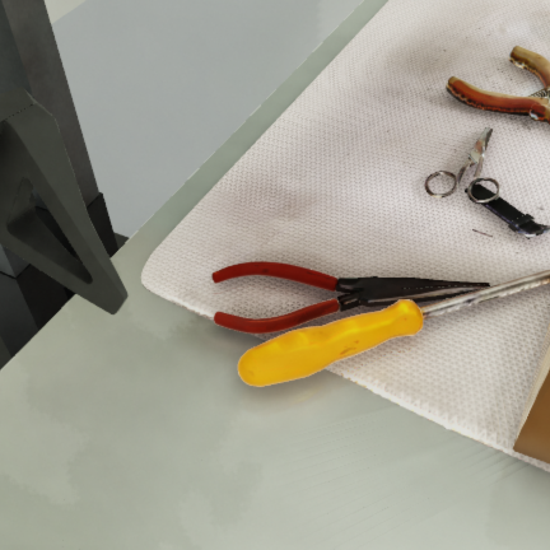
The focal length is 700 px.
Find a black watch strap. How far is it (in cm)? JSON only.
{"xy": [527, 228], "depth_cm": 43.4}
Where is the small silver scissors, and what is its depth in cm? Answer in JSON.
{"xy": [478, 157], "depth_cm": 48.7}
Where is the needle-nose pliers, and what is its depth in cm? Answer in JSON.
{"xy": [481, 98], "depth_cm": 52.3}
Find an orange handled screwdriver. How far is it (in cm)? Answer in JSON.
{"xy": [293, 362], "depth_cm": 36.6}
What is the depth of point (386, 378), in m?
0.377
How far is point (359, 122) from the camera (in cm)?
53.8
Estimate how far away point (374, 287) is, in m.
0.408
